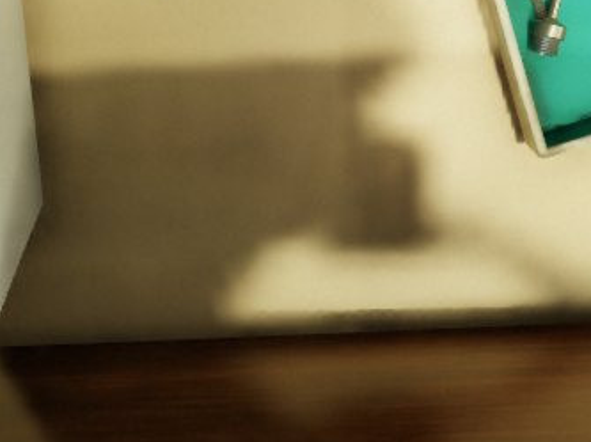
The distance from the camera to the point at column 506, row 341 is 28.2 cm.
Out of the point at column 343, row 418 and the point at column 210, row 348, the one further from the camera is the point at column 210, row 348.
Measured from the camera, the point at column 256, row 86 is 27.6 cm away.
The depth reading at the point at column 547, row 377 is 26.0 cm.
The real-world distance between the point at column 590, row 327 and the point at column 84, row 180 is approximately 13.4 cm.
